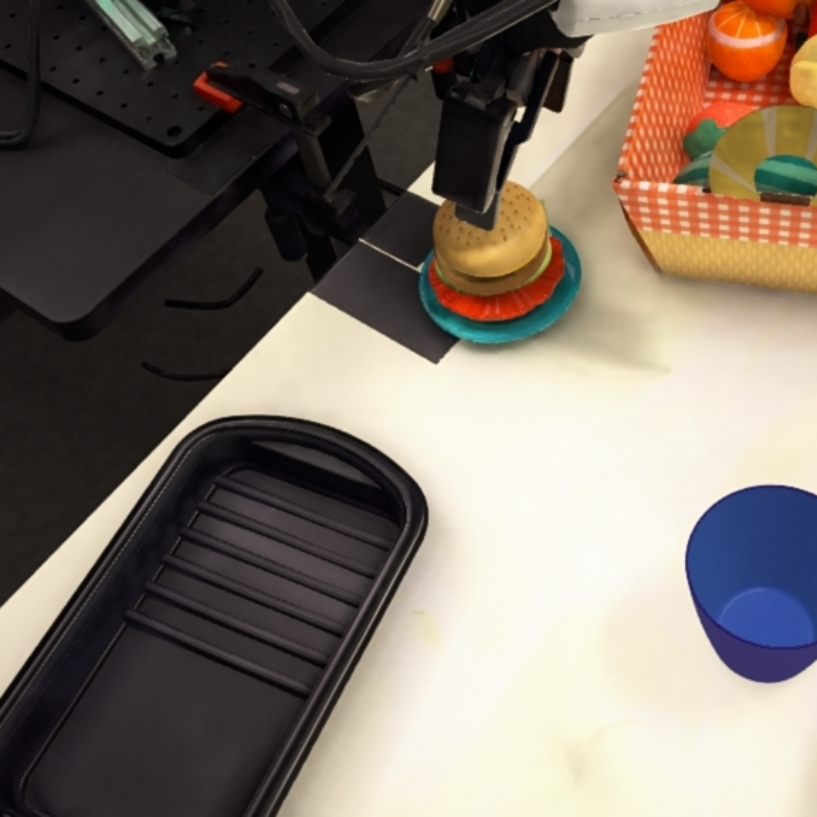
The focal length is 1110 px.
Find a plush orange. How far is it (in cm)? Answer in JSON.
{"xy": [734, 36], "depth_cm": 71.7}
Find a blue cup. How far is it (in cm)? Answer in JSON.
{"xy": [772, 619], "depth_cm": 54.5}
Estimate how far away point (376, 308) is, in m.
0.684
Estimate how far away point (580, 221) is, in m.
0.706
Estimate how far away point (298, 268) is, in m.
1.767
